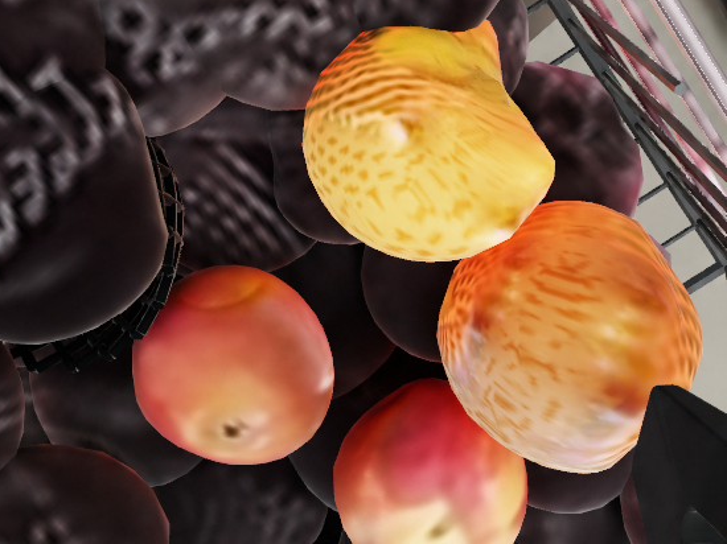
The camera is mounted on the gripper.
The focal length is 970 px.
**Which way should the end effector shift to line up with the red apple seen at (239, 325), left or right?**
It's left for the red apple seen at (239, 325).

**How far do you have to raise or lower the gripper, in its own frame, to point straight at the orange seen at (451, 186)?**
Move the gripper 2.0 inches down.

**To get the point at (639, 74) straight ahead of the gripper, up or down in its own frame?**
For pointing at the point at (639, 74), the required vertical shift in the gripper frame is down.

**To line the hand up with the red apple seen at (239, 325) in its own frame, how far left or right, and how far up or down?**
You'd move 0.7 inches left and 4.7 inches down.

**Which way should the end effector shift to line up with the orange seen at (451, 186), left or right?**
It's right for the orange seen at (451, 186).

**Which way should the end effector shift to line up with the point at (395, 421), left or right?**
It's right for the point at (395, 421).

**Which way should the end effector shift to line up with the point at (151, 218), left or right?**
It's left for the point at (151, 218).

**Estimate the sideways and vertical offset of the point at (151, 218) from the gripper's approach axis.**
The gripper should go 1.6 inches left and 2.6 inches down.

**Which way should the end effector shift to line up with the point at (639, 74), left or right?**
It's right for the point at (639, 74).

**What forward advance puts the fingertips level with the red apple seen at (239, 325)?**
I'd say 7.1 inches.

